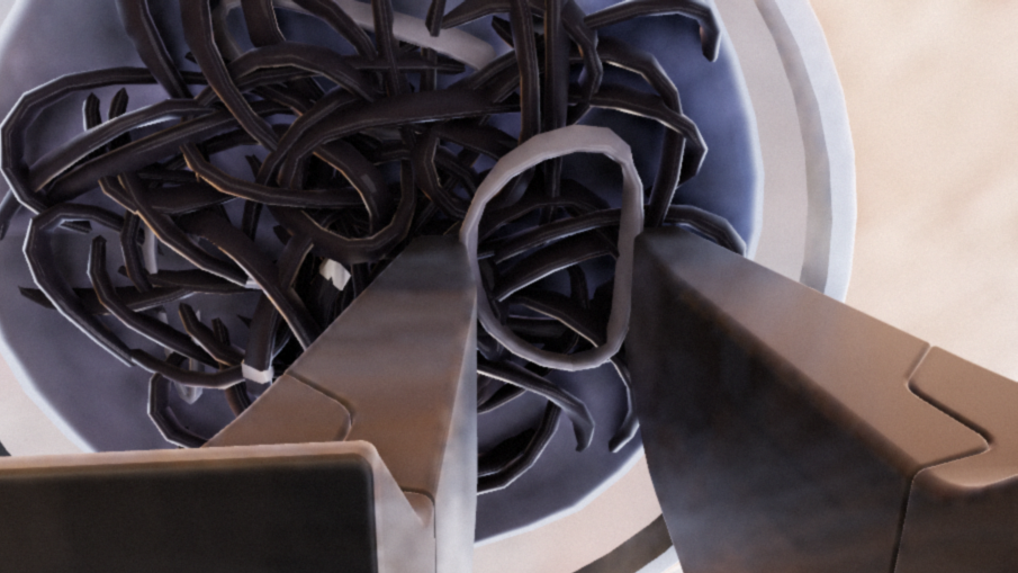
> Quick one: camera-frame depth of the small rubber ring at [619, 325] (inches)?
around 4.5 in
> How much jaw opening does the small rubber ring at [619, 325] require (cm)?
around 1.5 cm
